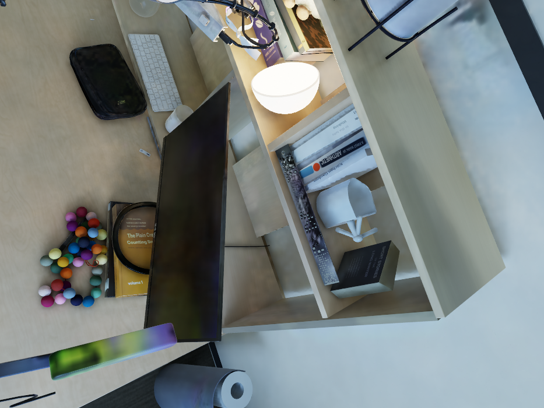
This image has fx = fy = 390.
[request] Give the 3D distance separating the long thin speckled slab near (x=299, y=201) and the black monitor near (x=188, y=275). I need it in centimeters.
[reply] 28.2 cm
[request] How far does the black case near (x=112, y=100) lie from the point of view of this shot in centimeters?
[reply] 116.0 cm
[request] Of the black monitor near (x=188, y=275) and the plant pot near (x=420, y=2), which one is farther from the camera?
[reply] the black monitor
[request] Quick one: the white glowing lamp near (x=281, y=87) or point (x=216, y=365), which is farther out from the camera?
[reply] point (x=216, y=365)
